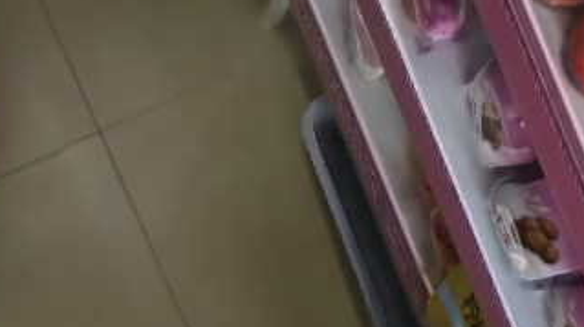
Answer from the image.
The point at [339, 174] and the point at [533, 234]: which of them is farther from the lens? the point at [339, 174]
Can you tell how far the point at [498, 154] is from the camera? about 86.1 centimetres
At what distance from the camera does the point at [551, 220] appear? about 83.6 centimetres
